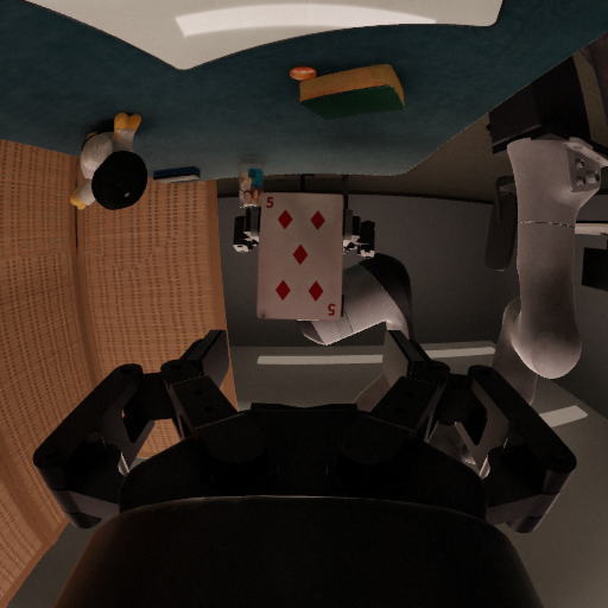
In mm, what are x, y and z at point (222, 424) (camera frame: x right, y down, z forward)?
(-18, 27, 64)

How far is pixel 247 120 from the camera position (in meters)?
0.423

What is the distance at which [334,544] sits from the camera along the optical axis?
2.1 centimetres

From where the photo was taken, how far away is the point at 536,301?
402 millimetres

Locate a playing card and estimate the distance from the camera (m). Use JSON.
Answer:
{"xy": [310, 247], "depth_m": 0.206}

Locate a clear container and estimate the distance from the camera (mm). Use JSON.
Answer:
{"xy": [252, 173], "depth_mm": 646}

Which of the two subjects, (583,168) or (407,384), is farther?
(583,168)

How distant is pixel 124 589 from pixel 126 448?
0.082m

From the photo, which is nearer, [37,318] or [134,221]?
[37,318]

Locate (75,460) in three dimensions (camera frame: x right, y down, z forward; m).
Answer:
(-0.057, 0.039, 0.056)

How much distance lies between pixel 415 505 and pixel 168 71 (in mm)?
380

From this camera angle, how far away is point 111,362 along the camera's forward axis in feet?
3.113

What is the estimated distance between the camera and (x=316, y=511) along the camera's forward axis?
0.97 inches

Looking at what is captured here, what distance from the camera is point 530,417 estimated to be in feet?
0.228

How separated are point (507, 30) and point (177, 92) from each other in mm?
358

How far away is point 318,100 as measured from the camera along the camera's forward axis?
11.89 inches

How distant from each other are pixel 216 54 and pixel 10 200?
752 millimetres

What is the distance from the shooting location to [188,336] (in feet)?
3.189

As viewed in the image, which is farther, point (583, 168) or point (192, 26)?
point (583, 168)
